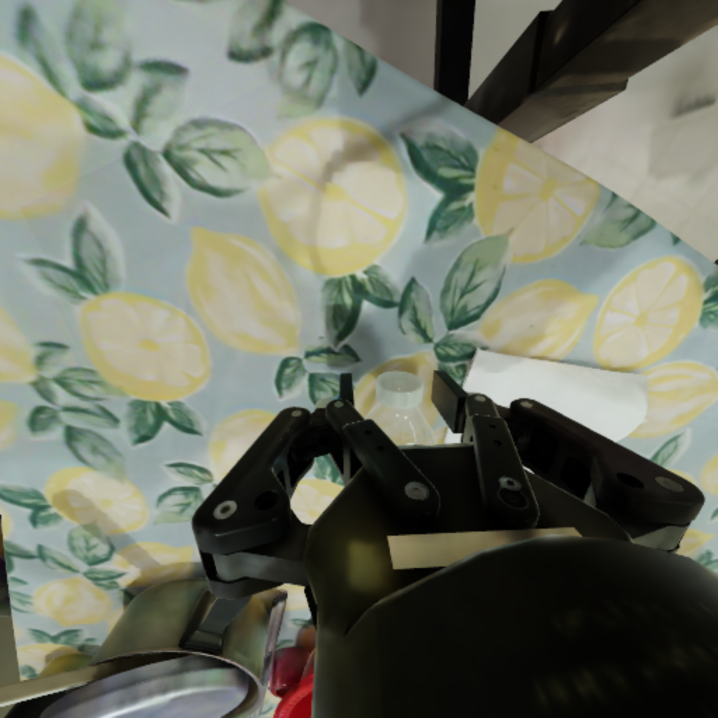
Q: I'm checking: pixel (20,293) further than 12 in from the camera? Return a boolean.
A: false
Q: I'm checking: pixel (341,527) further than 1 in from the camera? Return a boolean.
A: true
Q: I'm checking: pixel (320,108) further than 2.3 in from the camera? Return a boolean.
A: true
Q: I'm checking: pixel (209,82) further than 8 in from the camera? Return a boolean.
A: false
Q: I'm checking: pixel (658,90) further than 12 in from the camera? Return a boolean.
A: true
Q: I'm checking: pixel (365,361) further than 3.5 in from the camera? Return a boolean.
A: true
